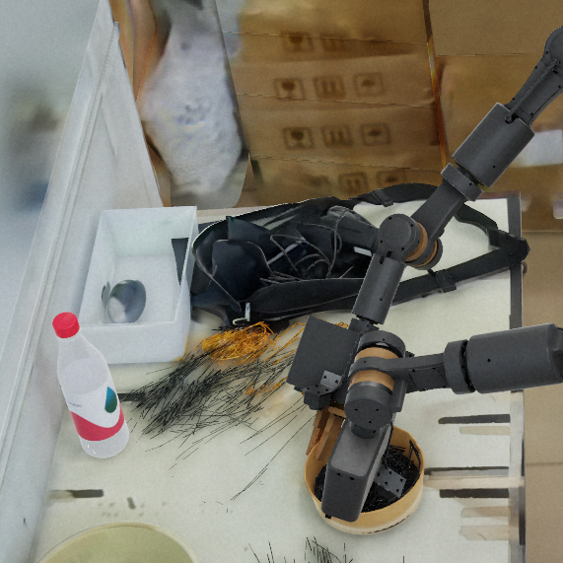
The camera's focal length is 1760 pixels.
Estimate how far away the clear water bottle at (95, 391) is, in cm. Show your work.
Actual size ≈ 6.2 cm
Opposite edges: (66, 401), (114, 385)
Size in the image = √((114 - 66)² + (401 - 385)²) = 51 px
Distance from the camera = focal length · actual size / size in the image = 1760 · 6.2 / 51 = 214.0 cm
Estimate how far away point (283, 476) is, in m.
2.166
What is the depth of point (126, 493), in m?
2.184
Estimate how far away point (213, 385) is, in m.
2.300
